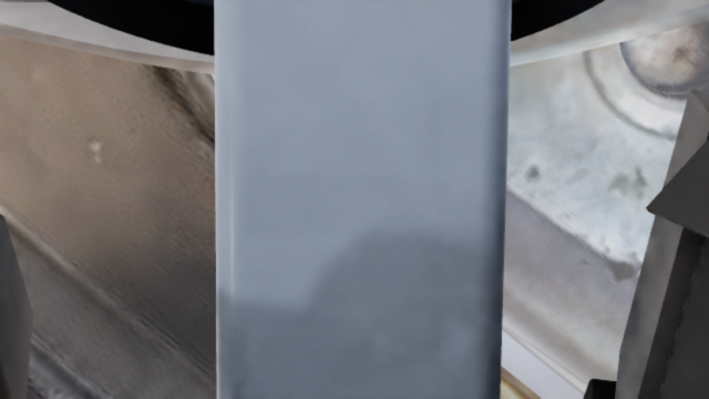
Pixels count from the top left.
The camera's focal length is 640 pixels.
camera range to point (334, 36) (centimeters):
6
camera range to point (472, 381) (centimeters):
6
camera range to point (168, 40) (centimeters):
9
